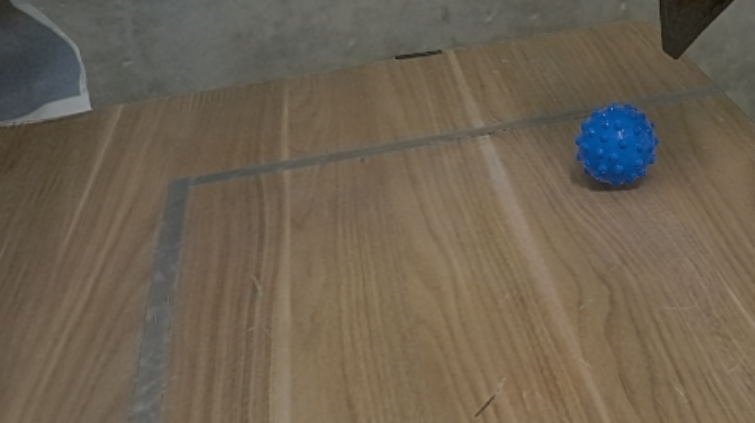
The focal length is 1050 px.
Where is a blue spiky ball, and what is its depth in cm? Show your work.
Location: (626, 133)
Endpoints: (578, 135), (656, 152)
Apparent span = √((656 - 578)² + (152 - 135)²) = 80 px
True span ≈ 6.0 cm
Depth = focal length × true span / apparent span = 1050 × 6.0 / 80 = 78.8 cm
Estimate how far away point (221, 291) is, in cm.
74.0
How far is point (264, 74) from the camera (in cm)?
111.2
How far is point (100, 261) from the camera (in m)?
0.799
